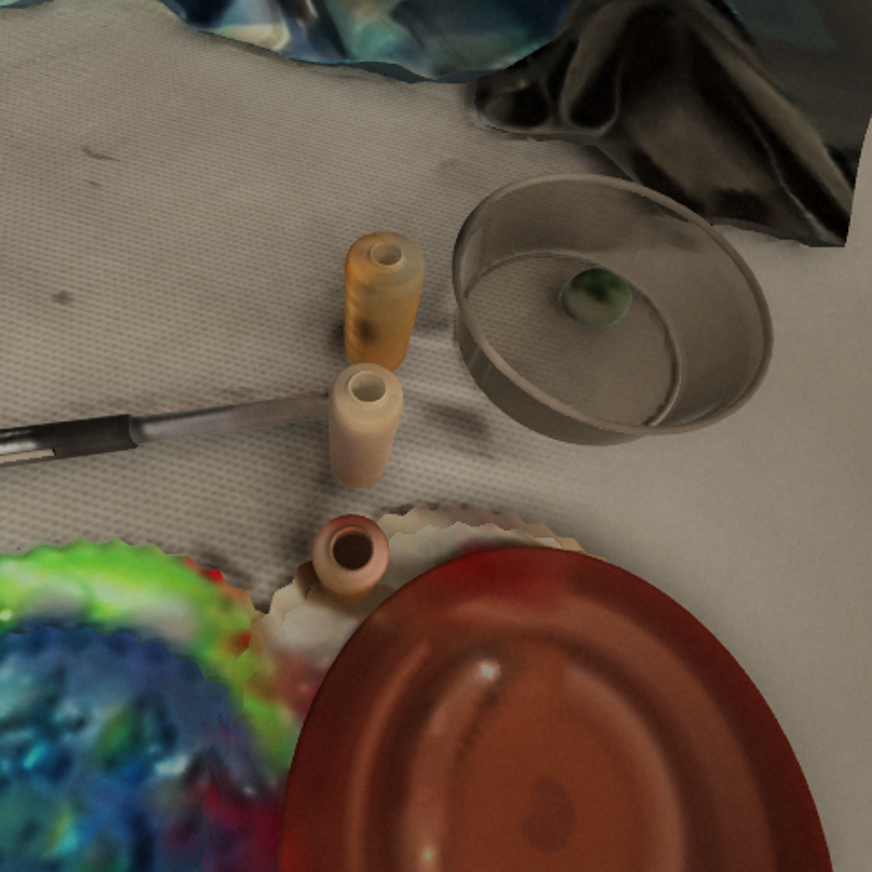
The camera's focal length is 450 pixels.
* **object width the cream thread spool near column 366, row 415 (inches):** 0.8
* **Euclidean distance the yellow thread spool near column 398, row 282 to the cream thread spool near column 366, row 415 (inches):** 1.9
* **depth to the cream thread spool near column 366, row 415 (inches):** 4.7
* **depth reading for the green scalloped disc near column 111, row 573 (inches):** 5.8
